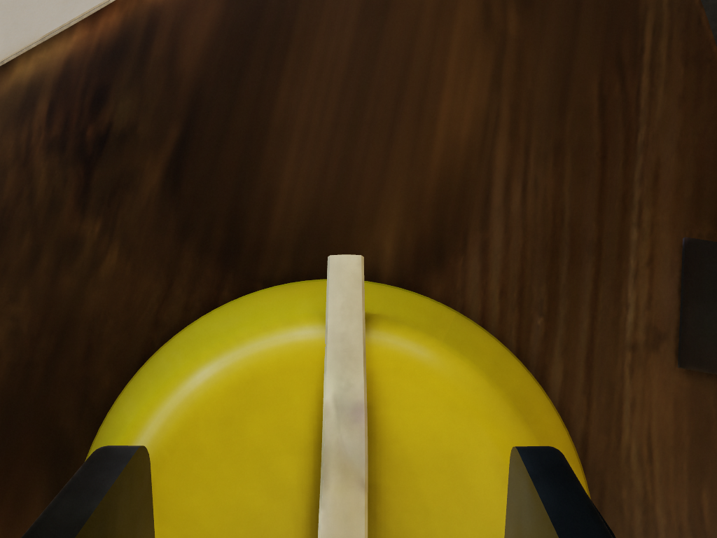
A string stretched from the spot at (391, 484) to the white spoon located at (339, 465) would measure 0.6 inches.
Looking through the camera, the white spoon located at (339, 465) is about 7.0 inches away.
The z-distance from the camera to the spot at (496, 214) is 10.8 inches.
